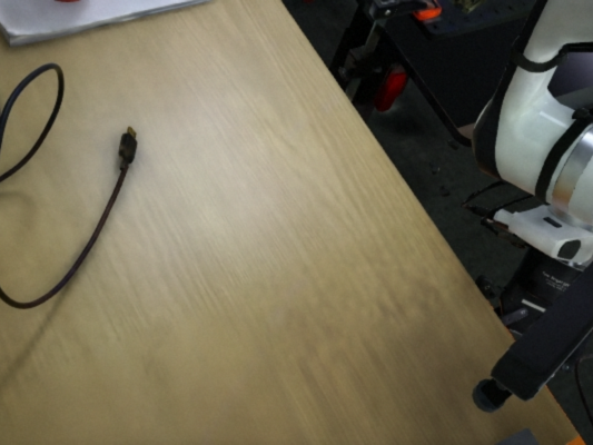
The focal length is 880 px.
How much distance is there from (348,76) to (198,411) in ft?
1.756

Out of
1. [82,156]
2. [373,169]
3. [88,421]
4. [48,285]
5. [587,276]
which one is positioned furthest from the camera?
[373,169]

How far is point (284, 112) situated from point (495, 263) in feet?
3.486

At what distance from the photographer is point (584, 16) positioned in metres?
0.746

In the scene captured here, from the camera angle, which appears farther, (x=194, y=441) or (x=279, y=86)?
(x=279, y=86)

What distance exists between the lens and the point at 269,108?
3.250 ft

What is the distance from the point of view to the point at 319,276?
889 mm

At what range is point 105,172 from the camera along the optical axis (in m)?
0.890

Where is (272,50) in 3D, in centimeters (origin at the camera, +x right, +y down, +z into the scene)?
(-2.9, -20.3, 103.9)

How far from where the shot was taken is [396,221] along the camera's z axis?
95.0cm

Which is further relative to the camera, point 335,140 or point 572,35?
point 335,140

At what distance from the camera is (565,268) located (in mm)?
967

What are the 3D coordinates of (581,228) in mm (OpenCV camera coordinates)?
(307, 7, 949)

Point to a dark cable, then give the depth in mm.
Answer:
[130, 140], 895 mm

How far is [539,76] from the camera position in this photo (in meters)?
0.847

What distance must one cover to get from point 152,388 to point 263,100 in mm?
368

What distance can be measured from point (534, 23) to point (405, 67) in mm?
297

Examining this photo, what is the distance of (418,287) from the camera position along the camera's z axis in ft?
2.991
